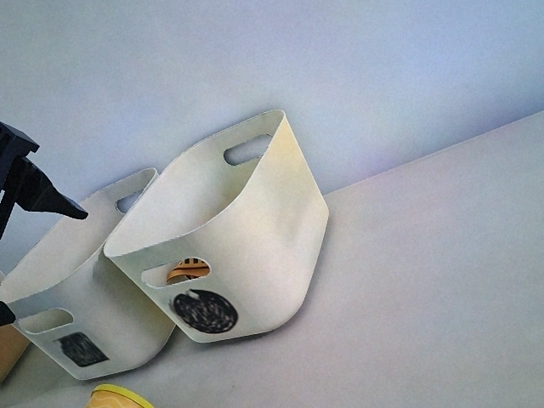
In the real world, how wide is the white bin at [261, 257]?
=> 22.5 centimetres
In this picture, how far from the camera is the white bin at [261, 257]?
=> 45.9 centimetres
